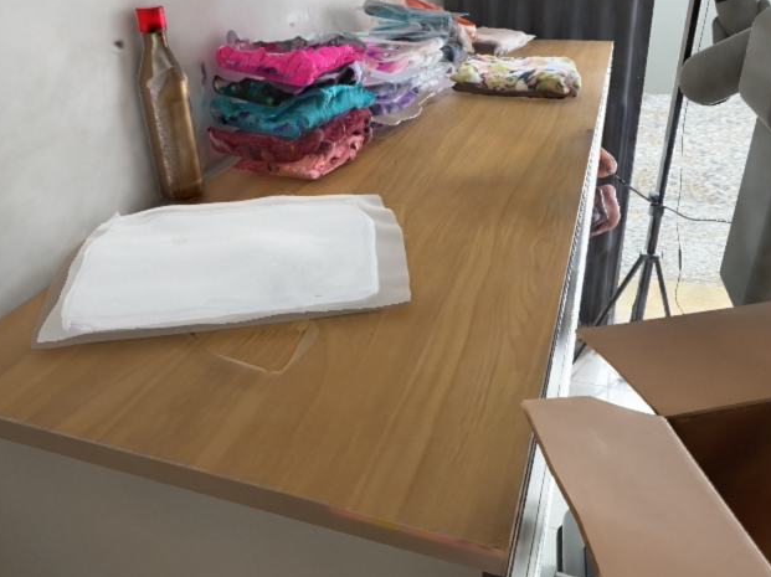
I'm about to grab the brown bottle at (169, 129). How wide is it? I'd say 0.06 metres.
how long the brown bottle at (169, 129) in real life close to 0.20 metres
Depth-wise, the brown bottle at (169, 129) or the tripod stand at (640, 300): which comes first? That would be the brown bottle.
